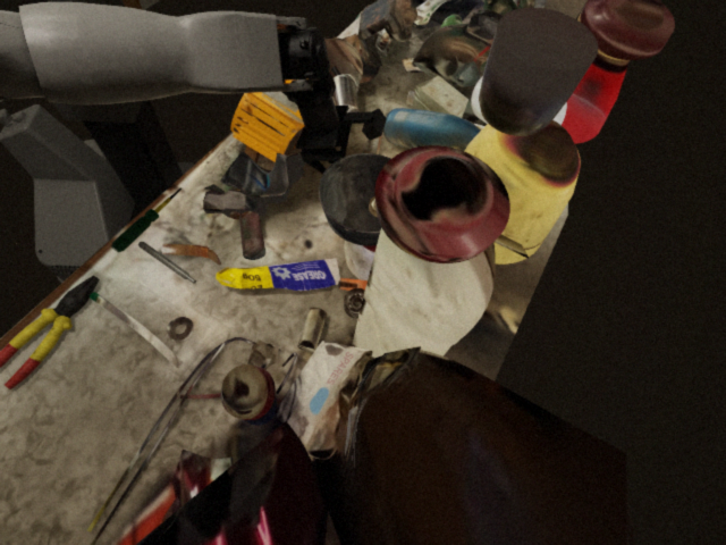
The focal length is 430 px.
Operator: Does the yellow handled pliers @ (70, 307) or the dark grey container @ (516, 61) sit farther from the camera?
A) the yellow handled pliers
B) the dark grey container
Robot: A
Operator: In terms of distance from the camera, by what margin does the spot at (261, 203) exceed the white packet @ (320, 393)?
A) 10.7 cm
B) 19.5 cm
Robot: B
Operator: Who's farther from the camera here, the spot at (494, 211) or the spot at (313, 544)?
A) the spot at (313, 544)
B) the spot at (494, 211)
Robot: B
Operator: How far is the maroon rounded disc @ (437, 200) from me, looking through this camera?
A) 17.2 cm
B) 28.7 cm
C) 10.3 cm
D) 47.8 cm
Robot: D
